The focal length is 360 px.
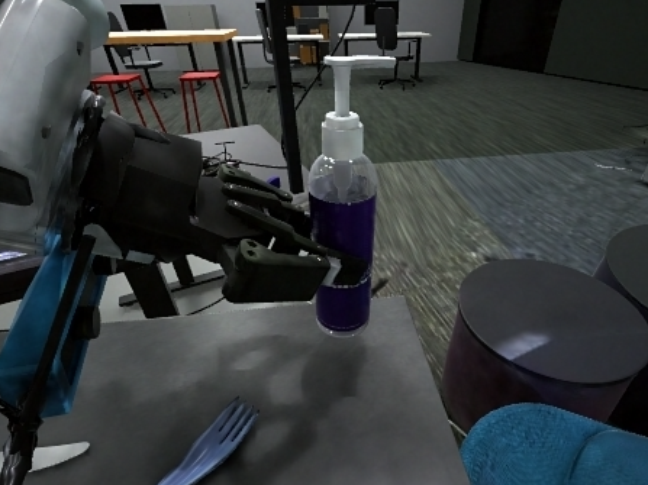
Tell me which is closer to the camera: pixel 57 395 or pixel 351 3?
pixel 57 395

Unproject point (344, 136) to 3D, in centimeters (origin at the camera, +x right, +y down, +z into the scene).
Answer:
(1.4, -6.3, 21.8)

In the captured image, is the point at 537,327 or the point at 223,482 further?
the point at 537,327

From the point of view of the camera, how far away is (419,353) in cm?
31.8

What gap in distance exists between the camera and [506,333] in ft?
2.901

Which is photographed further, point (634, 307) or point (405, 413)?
point (634, 307)

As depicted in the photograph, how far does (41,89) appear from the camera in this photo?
0.411ft

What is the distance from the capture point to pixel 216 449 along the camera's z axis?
0.260 metres

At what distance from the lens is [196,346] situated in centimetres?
35.0

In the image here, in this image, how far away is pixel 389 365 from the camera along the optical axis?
310mm

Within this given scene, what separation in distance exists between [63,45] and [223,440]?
25.3 cm

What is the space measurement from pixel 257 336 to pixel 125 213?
204 millimetres

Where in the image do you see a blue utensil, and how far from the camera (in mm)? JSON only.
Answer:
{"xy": [208, 458], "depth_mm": 255}

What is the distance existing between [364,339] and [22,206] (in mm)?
266

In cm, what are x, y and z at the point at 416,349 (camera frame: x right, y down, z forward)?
(8.8, 10.1, 32.2)

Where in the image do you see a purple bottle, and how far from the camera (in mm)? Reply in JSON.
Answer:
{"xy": [337, 207], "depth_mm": 233}

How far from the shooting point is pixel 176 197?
7.53 inches

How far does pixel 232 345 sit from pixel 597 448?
753mm

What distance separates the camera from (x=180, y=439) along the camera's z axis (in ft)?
0.895
